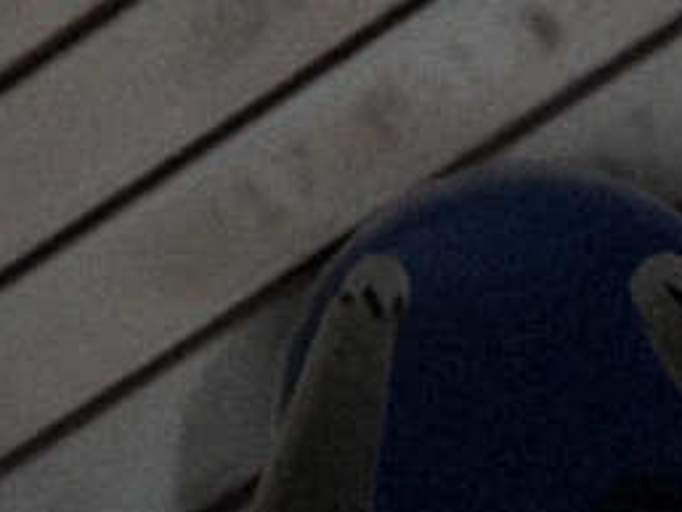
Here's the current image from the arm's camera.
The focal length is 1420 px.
Input: For this photo, is the surface at x=298, y=343 or the surface at x=14, y=173 closer to the camera?
Output: surface at x=298, y=343
Input: Is it the case that the surface at x=407, y=380 is closer to the camera than the surface at x=555, y=80? True or false?
Output: True
Input: Camera distance of the surface at x=6, y=226, in inches? Just the number.
Output: 7.7
Input: Please tell me the depth of the surface at x=532, y=96 as seen from the camera. In inches, please. Just the number.
Output: 7.3
